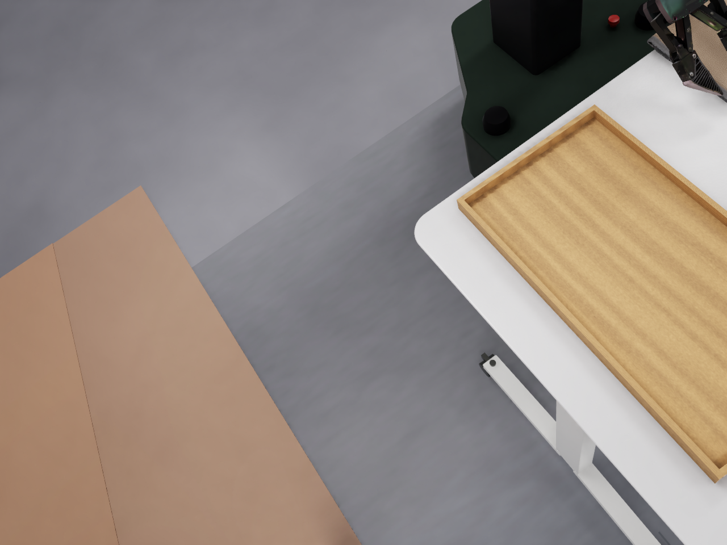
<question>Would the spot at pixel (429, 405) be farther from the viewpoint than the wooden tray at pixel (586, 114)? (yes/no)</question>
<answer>Yes</answer>
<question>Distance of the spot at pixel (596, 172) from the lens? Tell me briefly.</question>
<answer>The scene depth at the spot at pixel (596, 172) is 3ft.</answer>
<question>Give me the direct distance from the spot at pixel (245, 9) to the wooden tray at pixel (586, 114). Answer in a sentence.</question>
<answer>Measured point to point, the spot at pixel (245, 9) and the wooden tray at pixel (586, 114) are 6ft apart.</answer>
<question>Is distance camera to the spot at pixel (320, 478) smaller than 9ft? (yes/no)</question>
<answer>Yes</answer>
